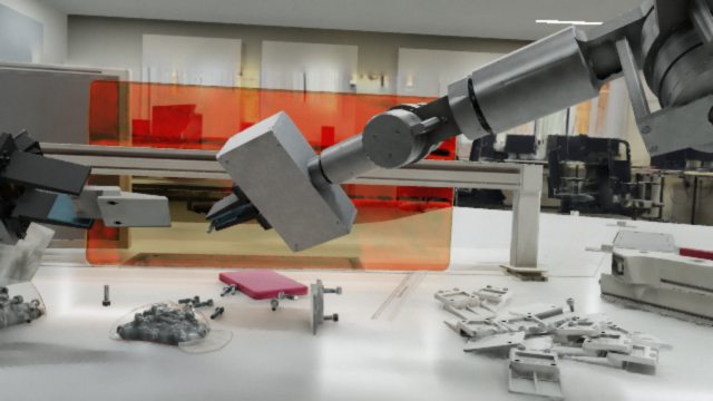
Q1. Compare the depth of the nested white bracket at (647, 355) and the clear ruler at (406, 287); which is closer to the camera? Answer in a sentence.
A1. In the depth comparison of the nested white bracket at (647, 355) and the clear ruler at (406, 287), the closer one is the nested white bracket.

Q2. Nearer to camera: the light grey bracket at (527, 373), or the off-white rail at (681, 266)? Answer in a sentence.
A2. Of the light grey bracket at (527, 373) and the off-white rail at (681, 266), the one in front from the camera's view is the light grey bracket.

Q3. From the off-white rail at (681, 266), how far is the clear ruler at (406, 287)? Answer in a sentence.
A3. The distance of the off-white rail at (681, 266) from the clear ruler at (406, 287) is about 14.6 in.

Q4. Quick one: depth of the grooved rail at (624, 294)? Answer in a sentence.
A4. Seen from the camera, the grooved rail at (624, 294) lies at a depth of 33.8 in.

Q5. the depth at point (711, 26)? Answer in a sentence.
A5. Point (711, 26) is at a depth of 14.1 in.

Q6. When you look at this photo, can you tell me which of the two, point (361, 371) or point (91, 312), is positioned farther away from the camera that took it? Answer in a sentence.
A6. Depth comparison of point (361, 371) and point (91, 312): the farther is point (91, 312).

